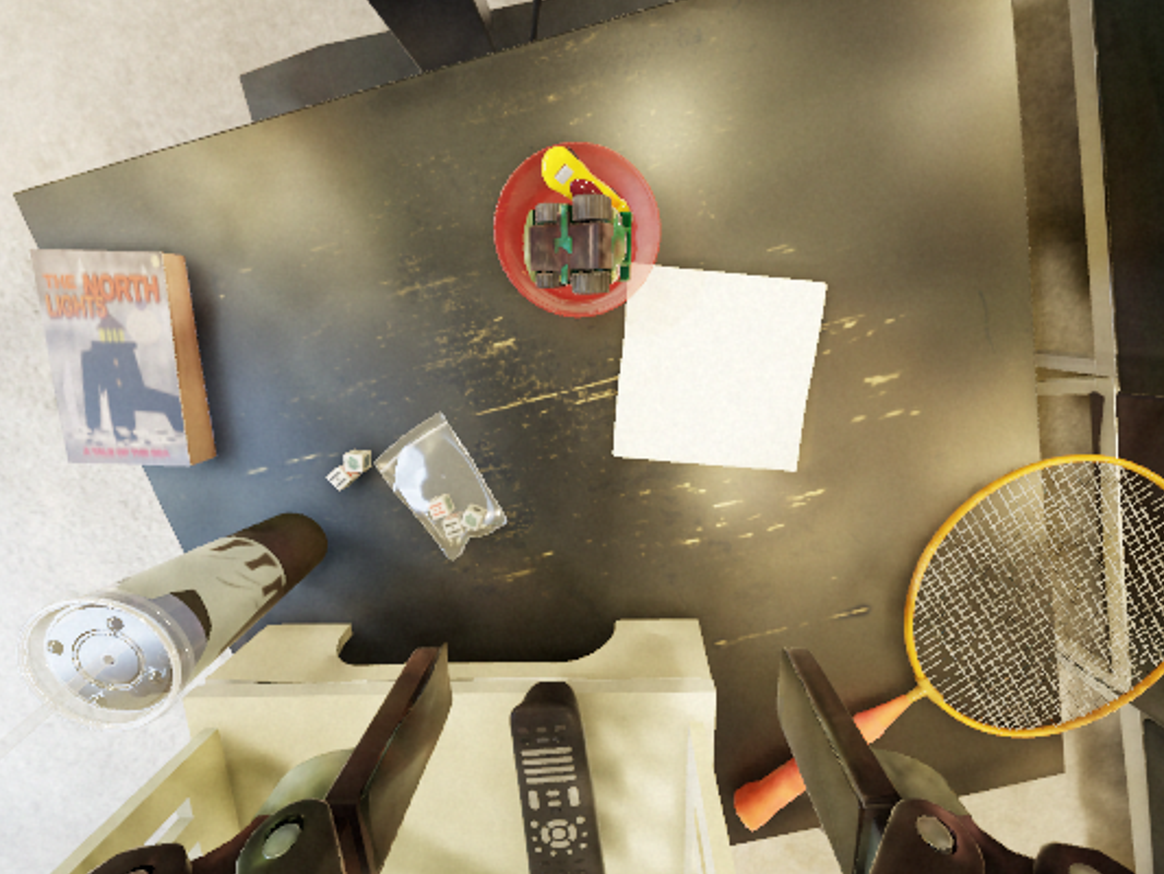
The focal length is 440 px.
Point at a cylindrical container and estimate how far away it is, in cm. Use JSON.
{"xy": [243, 567], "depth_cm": 32.4}
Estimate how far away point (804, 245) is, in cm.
36.6
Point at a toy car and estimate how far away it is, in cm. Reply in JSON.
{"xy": [564, 252], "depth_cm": 32.3}
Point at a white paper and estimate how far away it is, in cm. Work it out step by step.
Position in the image: (689, 359)
Edge pixels: (709, 465), (728, 273)
Apparent size = sqrt((728 - 709)^2 + (465 - 273)^2) = 193 px
Actual size ≈ 16.6 cm
Depth = focal length * actual size / apparent size = 440 * 16.6 / 193 = 37.8 cm
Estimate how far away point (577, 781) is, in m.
0.322
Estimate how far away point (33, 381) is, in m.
0.772
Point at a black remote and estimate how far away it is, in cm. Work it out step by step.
Position in the image: (551, 829)
Edge pixels: (522, 818), (597, 807)
Apparent size = sqrt((597 - 522)^2 + (818 - 807)^2) = 76 px
Actual size ≈ 5.7 cm
Depth = focal length * actual size / apparent size = 440 * 5.7 / 76 = 33.0 cm
